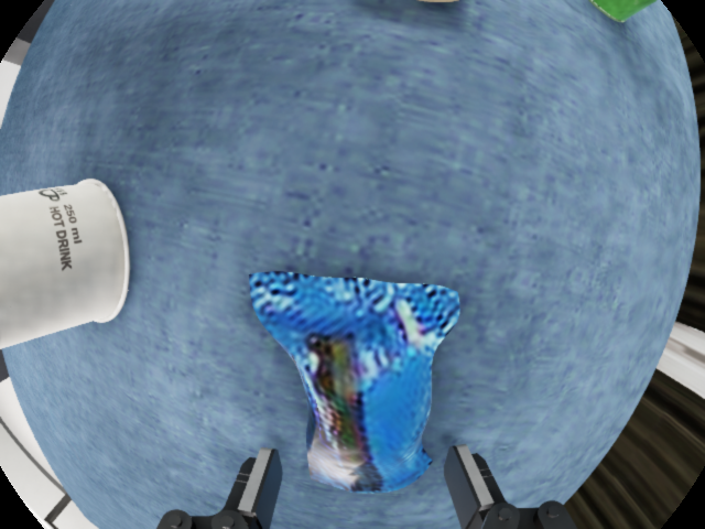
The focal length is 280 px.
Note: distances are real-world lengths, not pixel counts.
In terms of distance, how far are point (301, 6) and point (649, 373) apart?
31.8 cm

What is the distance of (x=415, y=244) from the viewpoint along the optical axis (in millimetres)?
100

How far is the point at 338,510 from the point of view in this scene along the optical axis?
0.417 feet

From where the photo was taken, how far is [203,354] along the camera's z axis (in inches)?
4.27

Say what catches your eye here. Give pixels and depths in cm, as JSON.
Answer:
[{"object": "blue wrapped snack packet", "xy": [356, 338], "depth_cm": 9.1}]

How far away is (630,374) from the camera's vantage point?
0.372 ft

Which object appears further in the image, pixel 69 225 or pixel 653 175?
pixel 653 175

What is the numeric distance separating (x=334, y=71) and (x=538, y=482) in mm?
275

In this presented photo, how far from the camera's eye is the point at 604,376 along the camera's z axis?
0.368 ft

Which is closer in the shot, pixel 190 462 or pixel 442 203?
pixel 442 203

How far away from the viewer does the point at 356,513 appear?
0.128m

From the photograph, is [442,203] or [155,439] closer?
[442,203]

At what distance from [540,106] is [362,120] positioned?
81 mm

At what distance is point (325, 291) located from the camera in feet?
0.301

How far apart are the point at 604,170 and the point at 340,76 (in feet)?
0.432

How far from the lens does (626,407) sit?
11.9 centimetres

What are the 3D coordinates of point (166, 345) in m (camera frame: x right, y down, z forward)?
(-0.088, 0.038, 0.108)

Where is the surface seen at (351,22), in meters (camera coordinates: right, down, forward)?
(0.000, -0.100, 0.085)
